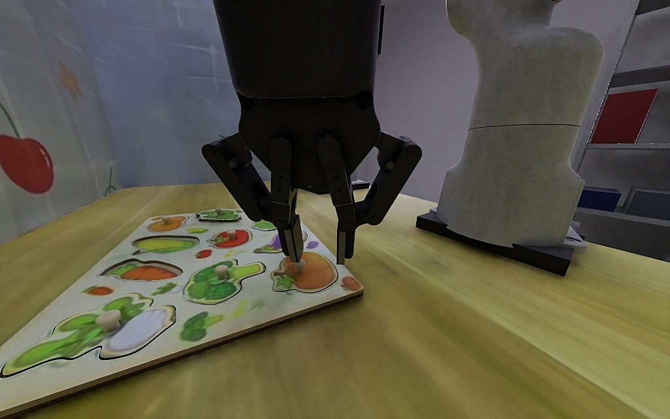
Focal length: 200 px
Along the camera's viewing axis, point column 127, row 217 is 345 mm out.
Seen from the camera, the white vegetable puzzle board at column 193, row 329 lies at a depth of 130 mm.
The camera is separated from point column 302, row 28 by 70 mm.
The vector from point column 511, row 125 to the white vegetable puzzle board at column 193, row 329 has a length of 361 mm.
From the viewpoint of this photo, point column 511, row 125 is 233 mm away.
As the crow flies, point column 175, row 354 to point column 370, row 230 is 259 mm.
